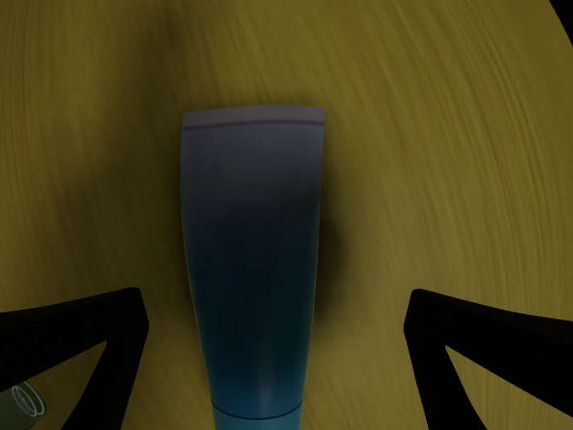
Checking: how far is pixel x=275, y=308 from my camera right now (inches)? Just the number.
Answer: 3.5
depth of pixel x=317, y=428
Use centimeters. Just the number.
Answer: 11.9
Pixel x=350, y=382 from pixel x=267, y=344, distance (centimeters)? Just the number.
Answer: 5.9
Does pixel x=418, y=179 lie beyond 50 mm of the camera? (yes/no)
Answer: yes
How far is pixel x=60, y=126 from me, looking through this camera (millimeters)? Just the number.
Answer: 111
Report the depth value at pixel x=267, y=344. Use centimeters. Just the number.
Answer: 8.6
